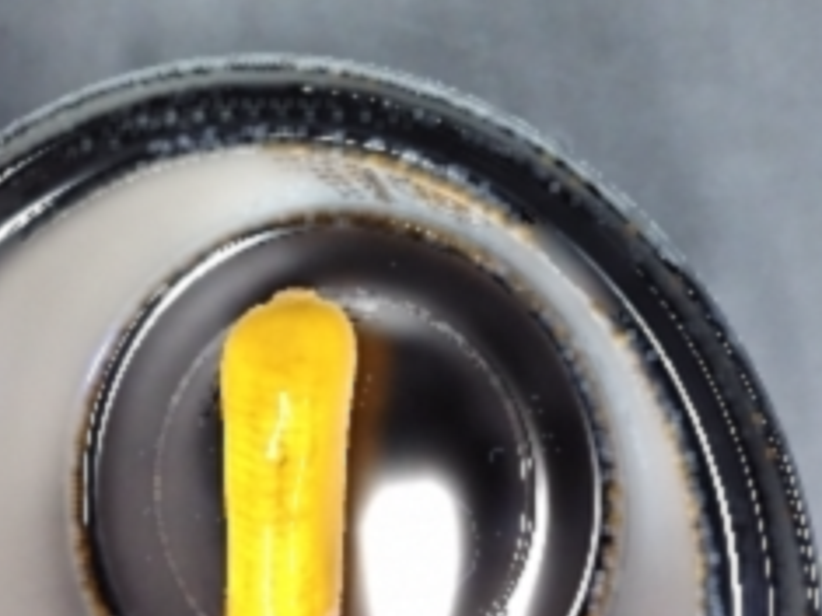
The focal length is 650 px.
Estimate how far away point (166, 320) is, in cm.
23.8
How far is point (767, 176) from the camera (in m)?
0.26
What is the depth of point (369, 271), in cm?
22.9
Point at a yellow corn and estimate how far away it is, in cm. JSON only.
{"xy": [281, 575], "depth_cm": 18.5}
